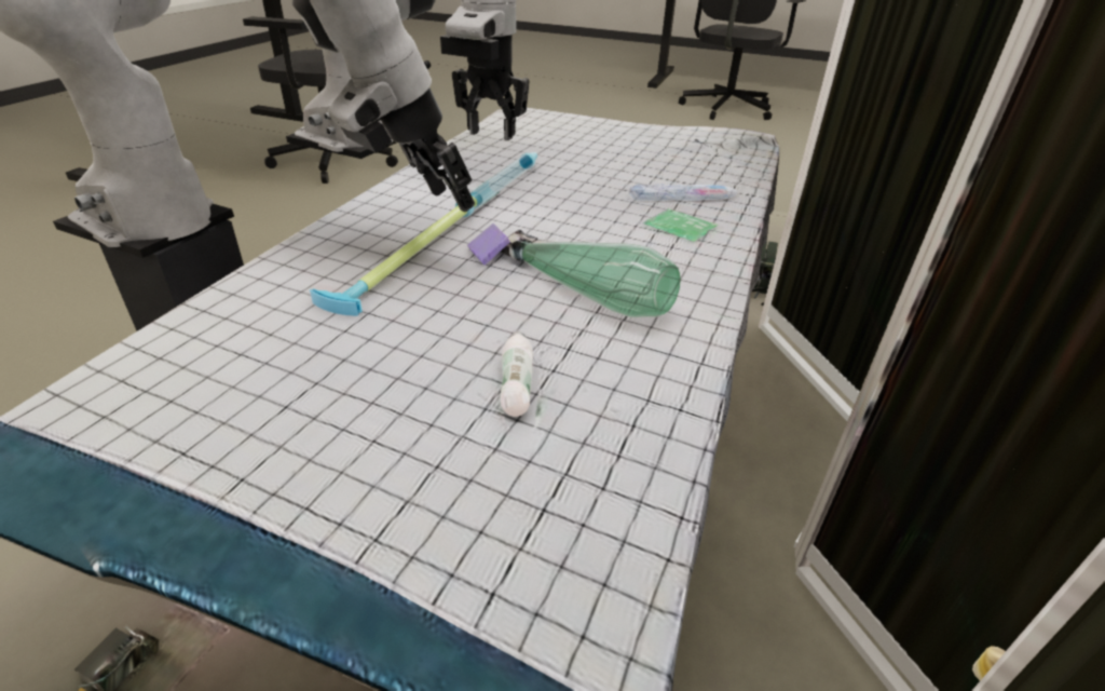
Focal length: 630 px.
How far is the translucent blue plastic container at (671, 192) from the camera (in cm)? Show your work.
True size: about 20.9 cm
Endpoints: (629, 192), (737, 192)
Size in the image = 737 - 629 = 108 px
Depth = focal length * true size / size in the image = 630 * 20.9 / 108 = 121.9 cm
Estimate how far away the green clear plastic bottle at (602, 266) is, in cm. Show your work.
True size: about 8.0 cm
Endpoints: (591, 300), (610, 243)
Size in the image = sqrt((610 - 591)^2 + (300 - 243)^2) = 60 px
Depth = focal length * true size / size in the image = 630 * 8.0 / 60 = 84.0 cm
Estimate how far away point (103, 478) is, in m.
0.59
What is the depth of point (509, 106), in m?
1.09
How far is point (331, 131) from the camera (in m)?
1.32
